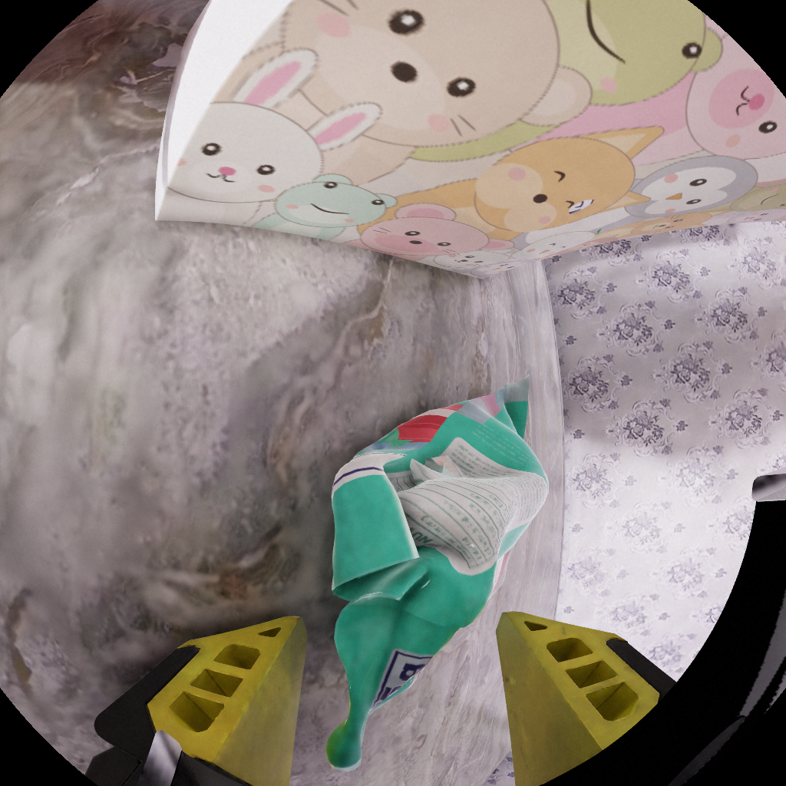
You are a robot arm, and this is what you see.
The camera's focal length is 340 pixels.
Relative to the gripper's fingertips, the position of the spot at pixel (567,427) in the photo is higher.
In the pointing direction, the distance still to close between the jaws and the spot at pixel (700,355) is 8 in.
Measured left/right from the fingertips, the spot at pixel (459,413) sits 1 in right.
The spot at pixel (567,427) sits 15 in from the camera.
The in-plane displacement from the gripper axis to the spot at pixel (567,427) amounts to 8 in right and 2 in down.
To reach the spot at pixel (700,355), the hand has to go right.
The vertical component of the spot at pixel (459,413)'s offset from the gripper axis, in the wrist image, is 2 in up.
